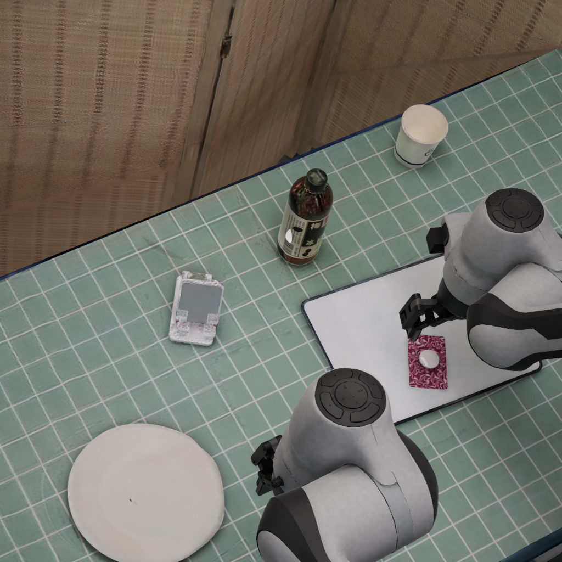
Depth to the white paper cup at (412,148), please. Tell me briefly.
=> Estimated at 7.7 ft.
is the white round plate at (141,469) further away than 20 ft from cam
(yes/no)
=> No.
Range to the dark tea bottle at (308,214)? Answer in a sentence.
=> It's roughly 7.1 ft from the lens.
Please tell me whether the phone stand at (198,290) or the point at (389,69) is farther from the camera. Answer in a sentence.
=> That's the point at (389,69).
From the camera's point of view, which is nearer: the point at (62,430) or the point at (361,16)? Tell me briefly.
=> the point at (62,430)
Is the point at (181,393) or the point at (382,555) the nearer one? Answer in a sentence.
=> The closer one is the point at (382,555).
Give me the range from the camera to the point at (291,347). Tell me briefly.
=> About 7.3 ft from the camera.
